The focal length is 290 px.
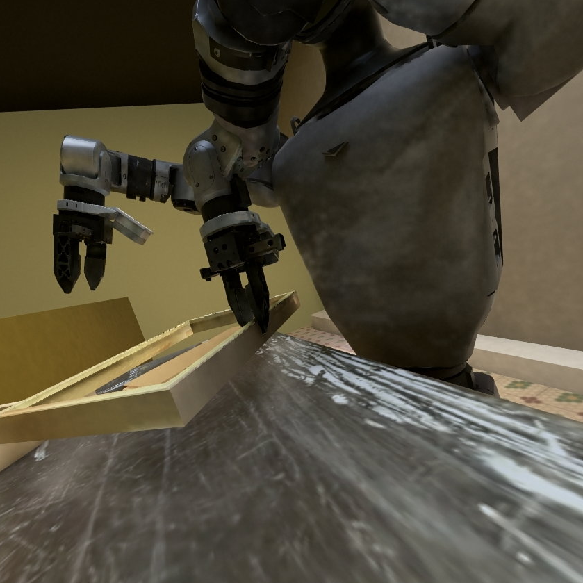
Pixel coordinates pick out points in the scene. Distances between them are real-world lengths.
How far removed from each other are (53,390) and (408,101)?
16.63 inches

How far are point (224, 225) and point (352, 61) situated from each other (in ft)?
0.652

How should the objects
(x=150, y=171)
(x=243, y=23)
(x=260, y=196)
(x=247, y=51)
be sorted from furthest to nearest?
1. (x=150, y=171)
2. (x=260, y=196)
3. (x=247, y=51)
4. (x=243, y=23)

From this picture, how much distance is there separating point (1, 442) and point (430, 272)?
41.7 centimetres

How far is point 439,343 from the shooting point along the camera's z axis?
0.306 m

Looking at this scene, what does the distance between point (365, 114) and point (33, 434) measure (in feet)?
1.257

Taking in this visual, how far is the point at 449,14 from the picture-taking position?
181mm

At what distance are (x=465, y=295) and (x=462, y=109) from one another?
149 millimetres

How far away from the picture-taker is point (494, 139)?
275 millimetres

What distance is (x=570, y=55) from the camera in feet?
0.658

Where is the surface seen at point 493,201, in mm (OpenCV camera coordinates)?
(188, -83, 290)

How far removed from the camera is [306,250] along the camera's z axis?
0.342 metres

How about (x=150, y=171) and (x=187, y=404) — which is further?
(x=150, y=171)

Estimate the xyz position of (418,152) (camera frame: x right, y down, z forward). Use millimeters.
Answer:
(98, -108, 240)

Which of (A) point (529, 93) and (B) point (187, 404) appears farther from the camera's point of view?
(A) point (529, 93)

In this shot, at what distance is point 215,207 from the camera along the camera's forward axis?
281 millimetres

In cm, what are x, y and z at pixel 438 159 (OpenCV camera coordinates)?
(11.2, -10.1, 23.7)

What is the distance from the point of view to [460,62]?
22.5 centimetres

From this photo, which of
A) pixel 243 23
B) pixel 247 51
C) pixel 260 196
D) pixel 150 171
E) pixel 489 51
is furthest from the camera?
pixel 150 171

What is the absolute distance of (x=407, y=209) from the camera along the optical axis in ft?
0.833

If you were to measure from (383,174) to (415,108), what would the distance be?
0.159ft

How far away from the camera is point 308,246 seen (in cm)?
33.3

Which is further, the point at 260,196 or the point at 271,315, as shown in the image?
the point at 260,196
